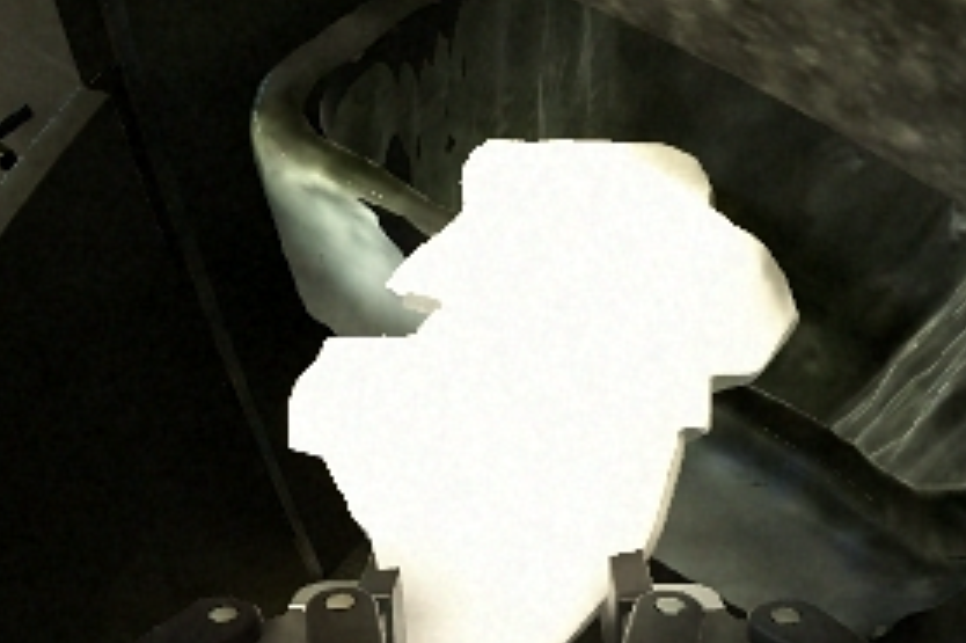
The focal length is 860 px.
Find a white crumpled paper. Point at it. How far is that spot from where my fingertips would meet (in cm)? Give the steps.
Where the fingertips would meet: at (509, 557), depth: about 18.3 cm
White crumpled paper: at (602, 251), depth: about 15.9 cm
Forward = object depth - fingertip depth = 15.9 - 18.3 = -2.4 cm
Right of the fingertips: about 1.8 cm
Down from the fingertips: about -6.2 cm
Straight-line distance = sqrt(forward^2 + right^2 + down^2) = sqrt((-2.4)^2 + 1.8^2 + (-6.2)^2) = 6.9 cm
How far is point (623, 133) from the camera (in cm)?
68.8
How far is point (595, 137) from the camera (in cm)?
66.9
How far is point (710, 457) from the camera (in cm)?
30.5
